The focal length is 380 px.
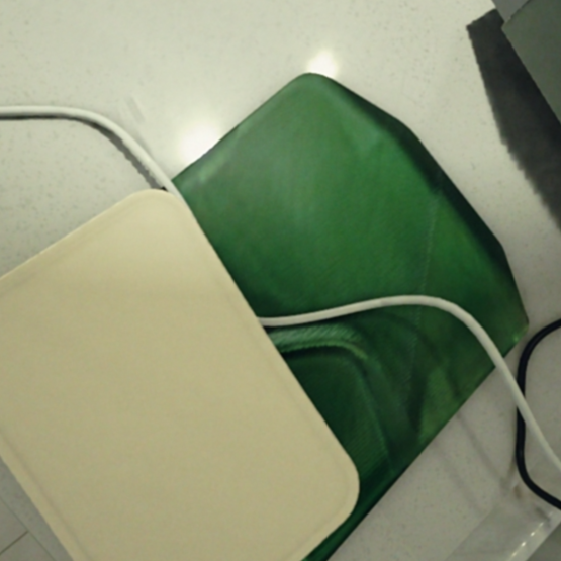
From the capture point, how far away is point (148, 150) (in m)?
0.31

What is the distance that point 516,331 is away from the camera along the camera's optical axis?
0.35 meters

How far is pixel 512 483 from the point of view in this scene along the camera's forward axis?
0.35 meters

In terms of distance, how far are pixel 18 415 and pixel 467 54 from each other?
1.554 ft

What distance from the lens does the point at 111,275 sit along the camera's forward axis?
0.24m

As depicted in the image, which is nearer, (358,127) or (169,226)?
(169,226)

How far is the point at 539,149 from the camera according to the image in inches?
15.24

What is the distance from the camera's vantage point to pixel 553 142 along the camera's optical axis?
0.39 meters

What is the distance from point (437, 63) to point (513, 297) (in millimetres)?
230

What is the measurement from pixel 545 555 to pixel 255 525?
0.24 metres

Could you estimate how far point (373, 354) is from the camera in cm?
32.0

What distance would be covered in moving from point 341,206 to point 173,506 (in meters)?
0.25

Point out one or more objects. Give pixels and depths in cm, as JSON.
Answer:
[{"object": "cream box", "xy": [138, 500], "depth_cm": 22.7}, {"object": "white power cable", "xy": [470, 321], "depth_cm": 28.1}]

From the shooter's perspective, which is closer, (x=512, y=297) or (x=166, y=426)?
(x=166, y=426)

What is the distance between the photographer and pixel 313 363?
12.15 inches

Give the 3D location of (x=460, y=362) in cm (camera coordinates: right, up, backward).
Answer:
(15.8, -7.3, -33.7)

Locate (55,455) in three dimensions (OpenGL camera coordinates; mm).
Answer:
(-134, -104, -221)
